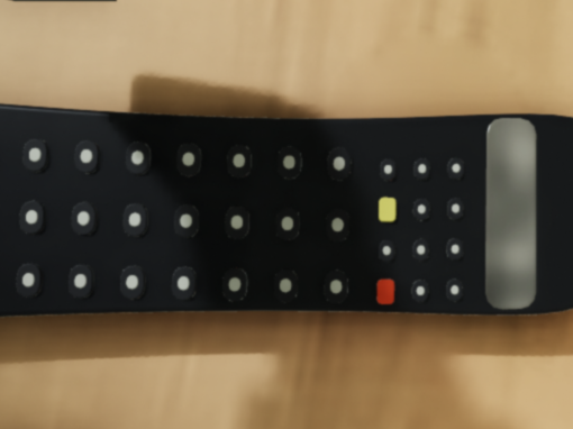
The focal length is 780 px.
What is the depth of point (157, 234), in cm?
17.1
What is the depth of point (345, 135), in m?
0.175
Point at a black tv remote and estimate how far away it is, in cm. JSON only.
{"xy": [212, 191], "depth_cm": 17.3}
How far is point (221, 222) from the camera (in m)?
0.172
